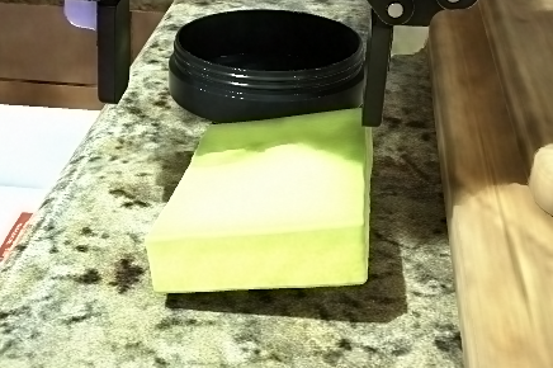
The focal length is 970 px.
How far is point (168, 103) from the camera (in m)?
0.46
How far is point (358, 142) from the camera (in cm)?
35.1
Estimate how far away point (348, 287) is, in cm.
32.4
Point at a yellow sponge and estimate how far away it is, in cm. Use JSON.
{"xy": [317, 216], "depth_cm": 29.6}
